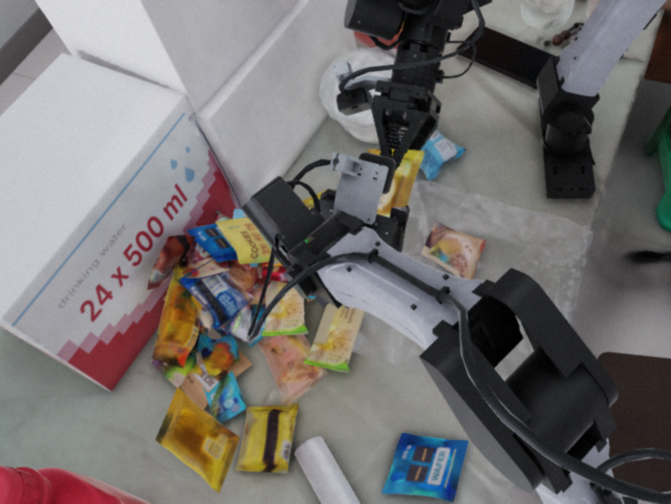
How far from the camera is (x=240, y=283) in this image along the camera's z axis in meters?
0.87

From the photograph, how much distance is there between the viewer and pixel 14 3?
2061 mm

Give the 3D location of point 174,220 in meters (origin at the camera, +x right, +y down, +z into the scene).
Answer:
(-0.224, -0.044, 0.872)

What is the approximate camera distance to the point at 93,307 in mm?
797

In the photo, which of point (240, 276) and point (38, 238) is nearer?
point (38, 238)

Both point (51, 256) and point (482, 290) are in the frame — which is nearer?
point (482, 290)

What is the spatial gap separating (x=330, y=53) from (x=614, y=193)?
87.4 centimetres

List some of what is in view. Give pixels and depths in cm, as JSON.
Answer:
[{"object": "cake packet", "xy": [190, 429], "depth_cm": 81.2}, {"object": "rice bar packet", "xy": [450, 255], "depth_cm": 88.3}]

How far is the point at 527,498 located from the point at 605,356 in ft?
1.20

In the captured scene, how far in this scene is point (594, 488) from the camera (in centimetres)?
43.8

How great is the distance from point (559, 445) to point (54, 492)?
1.531 ft

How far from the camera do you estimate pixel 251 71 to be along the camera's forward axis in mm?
864

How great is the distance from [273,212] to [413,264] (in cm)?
19.8

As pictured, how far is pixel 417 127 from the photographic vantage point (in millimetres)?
744

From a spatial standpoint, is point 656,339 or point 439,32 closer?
point 439,32

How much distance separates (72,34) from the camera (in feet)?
2.83

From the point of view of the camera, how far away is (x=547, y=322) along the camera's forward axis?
409 mm

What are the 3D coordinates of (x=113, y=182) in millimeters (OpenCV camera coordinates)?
(-264, -83, 749)
